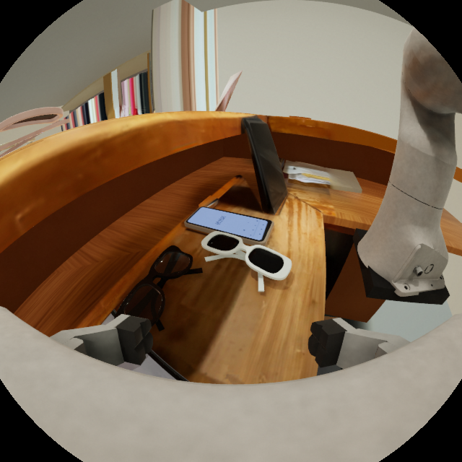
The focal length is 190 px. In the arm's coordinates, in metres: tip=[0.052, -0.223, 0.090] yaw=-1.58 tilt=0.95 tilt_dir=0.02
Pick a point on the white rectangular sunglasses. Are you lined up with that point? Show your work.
White rectangular sunglasses: pixel (280, 263)
Going straight down, the gripper lands at: (233, 384)
Error right in the image ≈ 0.070 m
Error up in the image ≈ 0.166 m
Image right, in the arm's axes = (cos(yaw), sin(yaw)) = (cos(-1.58), sin(-1.58)) = (-0.009, -1.000)
Image up, in the arm's axes = (-sin(yaw), cos(yaw)) = (1.000, -0.009)
Move = error right × image right + error up × image up = 0.070 × (-0.009, -1.000) + 0.166 × (1.000, -0.009) = (0.165, -0.071) m
Goal = tip + move = (0.052, -0.223) + (0.165, -0.071) = (0.217, -0.294) m
Length of the move = √(0.165² + (-0.071)²) = 0.180 m
Lined up (within 0.02 m)? 0.180 ≥ 0.02, so no
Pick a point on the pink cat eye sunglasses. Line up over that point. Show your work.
Pink cat eye sunglasses: pixel (54, 117)
Going straight down, the gripper lands at: (233, 384)
Error right in the image ≈ -0.173 m
Error up in the image ≈ 0.109 m
Image right, in the arm's axes = (cos(yaw), sin(yaw)) = (cos(-1.58), sin(-1.58)) = (-0.009, -1.000)
Image up, in the arm's axes = (-sin(yaw), cos(yaw)) = (1.000, -0.009)
Move = error right × image right + error up × image up = -0.173 × (-0.009, -1.000) + 0.109 × (1.000, -0.009) = (0.111, 0.172) m
Goal = tip + move = (0.052, -0.223) + (0.111, 0.172) = (0.163, -0.051) m
Length of the move = √(0.111² + 0.172²) = 0.205 m
Lined up to begin with (within 0.02 m)? 0.205 ≥ 0.02, so no
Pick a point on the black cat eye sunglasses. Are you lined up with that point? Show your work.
Black cat eye sunglasses: pixel (177, 263)
Going straight down, the gripper lands at: (233, 384)
Error right in the image ≈ -0.086 m
Error up in the image ≈ 0.165 m
Image right, in the arm's axes = (cos(yaw), sin(yaw)) = (cos(-1.58), sin(-1.58)) = (-0.009, -1.000)
Image up, in the arm's axes = (-sin(yaw), cos(yaw)) = (1.000, -0.009)
Move = error right × image right + error up × image up = -0.086 × (-0.009, -1.000) + 0.165 × (1.000, -0.009) = (0.166, 0.085) m
Goal = tip + move = (0.052, -0.223) + (0.166, 0.085) = (0.218, -0.138) m
Length of the move = √(0.166² + 0.085²) = 0.186 m
Lined up (within 0.02 m)? 0.186 ≥ 0.02, so no
